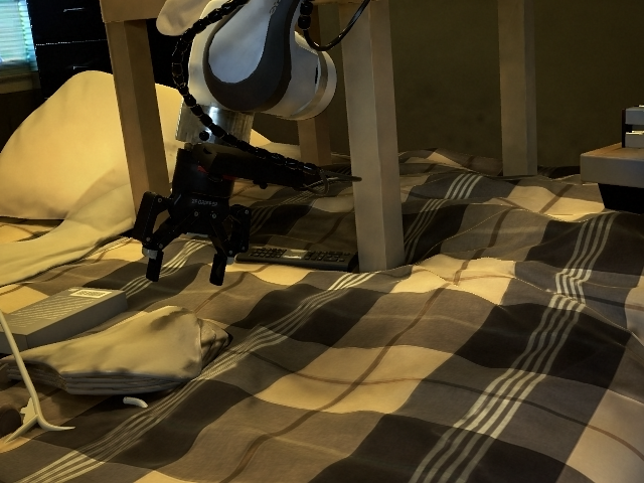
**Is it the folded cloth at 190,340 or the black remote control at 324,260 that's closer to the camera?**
The folded cloth

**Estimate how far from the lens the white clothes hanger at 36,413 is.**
Approximately 83.3 cm

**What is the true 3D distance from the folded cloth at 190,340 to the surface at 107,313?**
Approximately 25.0 cm

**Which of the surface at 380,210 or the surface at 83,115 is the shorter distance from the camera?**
The surface at 380,210

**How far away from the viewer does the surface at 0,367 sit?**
Approximately 102.0 cm

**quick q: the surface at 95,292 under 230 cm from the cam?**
Yes

